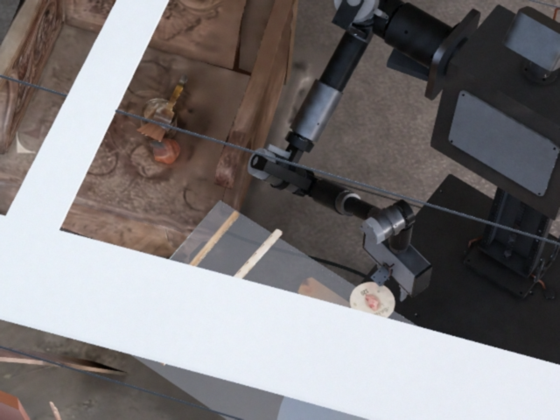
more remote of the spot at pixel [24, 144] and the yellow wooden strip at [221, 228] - the spot at pixel [24, 144]
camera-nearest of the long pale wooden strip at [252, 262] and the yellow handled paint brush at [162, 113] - the long pale wooden strip
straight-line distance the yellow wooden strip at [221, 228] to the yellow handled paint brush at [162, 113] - 0.66 m
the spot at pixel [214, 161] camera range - 4.25 m
